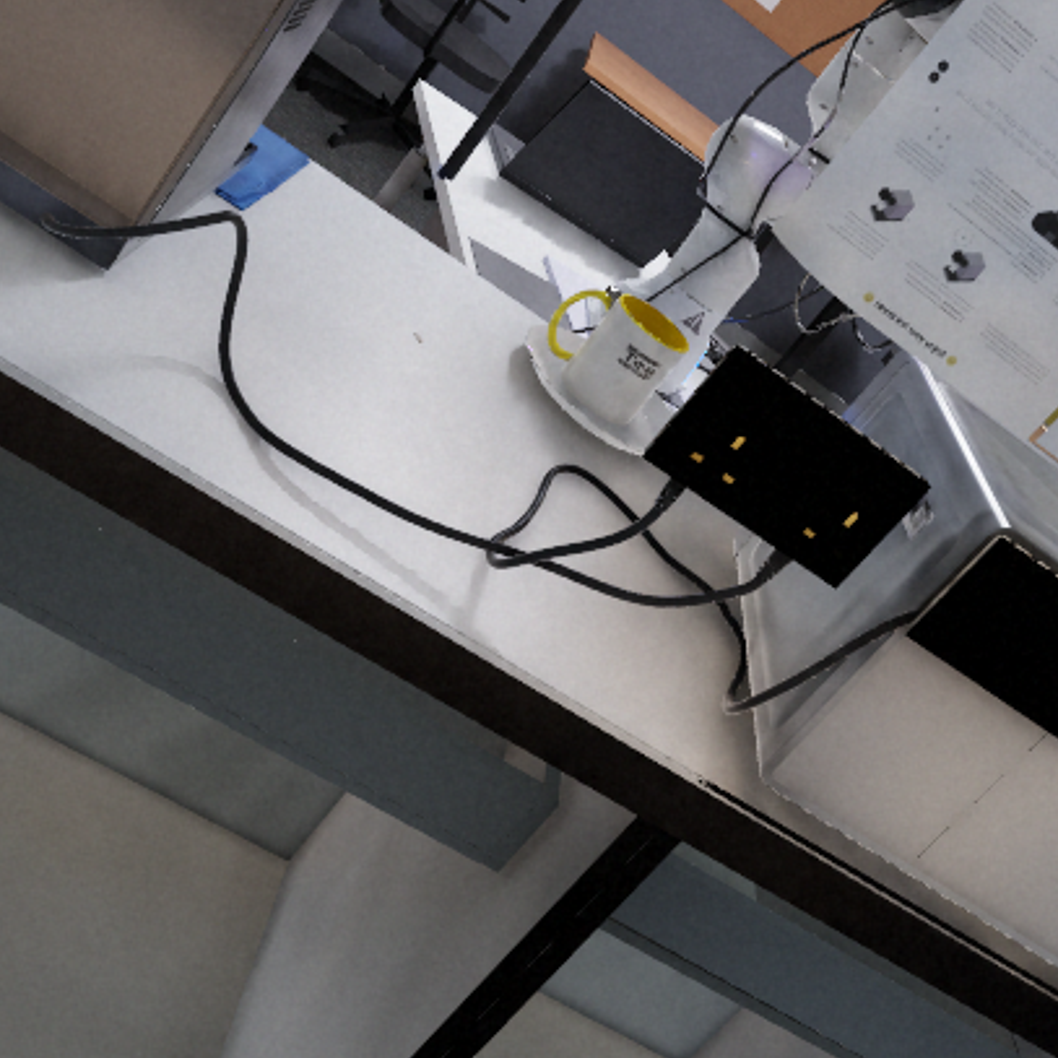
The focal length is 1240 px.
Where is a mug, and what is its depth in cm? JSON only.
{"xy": [612, 349], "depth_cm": 113.1}
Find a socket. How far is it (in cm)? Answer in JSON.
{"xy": [781, 432], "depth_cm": 69.3}
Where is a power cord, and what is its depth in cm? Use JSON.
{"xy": [448, 534], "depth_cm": 78.3}
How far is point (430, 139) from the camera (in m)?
2.043
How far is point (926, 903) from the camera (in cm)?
85.6
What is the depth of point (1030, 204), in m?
0.657
